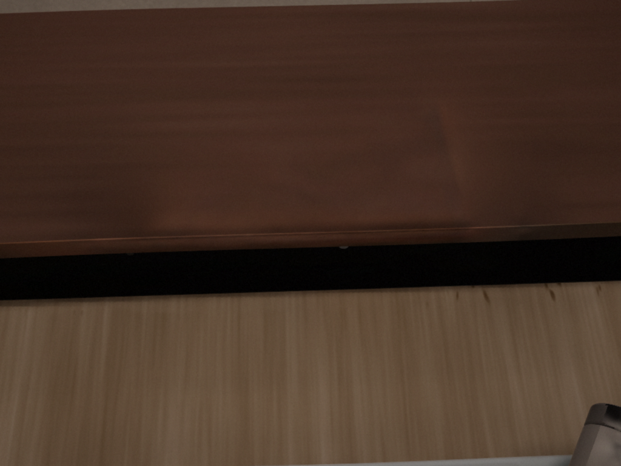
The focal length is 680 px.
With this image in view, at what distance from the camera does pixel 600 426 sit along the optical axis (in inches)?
10.85

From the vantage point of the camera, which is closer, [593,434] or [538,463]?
[593,434]

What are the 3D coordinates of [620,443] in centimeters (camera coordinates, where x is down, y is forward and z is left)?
(8.3, 26.9, -12.3)

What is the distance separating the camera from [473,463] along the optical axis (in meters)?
0.303

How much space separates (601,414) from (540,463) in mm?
41

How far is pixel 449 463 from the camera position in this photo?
30.3cm

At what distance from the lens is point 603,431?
0.898 ft

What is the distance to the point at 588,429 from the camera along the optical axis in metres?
0.280

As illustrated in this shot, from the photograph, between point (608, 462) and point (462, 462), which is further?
point (462, 462)

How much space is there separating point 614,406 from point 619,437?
0.044 ft

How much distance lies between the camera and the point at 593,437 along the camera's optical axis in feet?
0.902

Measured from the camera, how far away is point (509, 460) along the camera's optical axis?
0.304m

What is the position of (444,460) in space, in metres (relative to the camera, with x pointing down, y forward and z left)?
(0.103, 0.306, -0.061)

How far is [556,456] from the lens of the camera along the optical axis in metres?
0.306

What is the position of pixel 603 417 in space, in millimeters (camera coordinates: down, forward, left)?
(76, 277, -120)

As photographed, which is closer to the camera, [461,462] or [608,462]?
[608,462]

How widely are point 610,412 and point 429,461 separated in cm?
8.1

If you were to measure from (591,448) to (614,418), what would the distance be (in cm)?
1.6

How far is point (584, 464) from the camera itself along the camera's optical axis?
27.0 cm

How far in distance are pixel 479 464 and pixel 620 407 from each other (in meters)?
0.066

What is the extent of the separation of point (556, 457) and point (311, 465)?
0.362ft
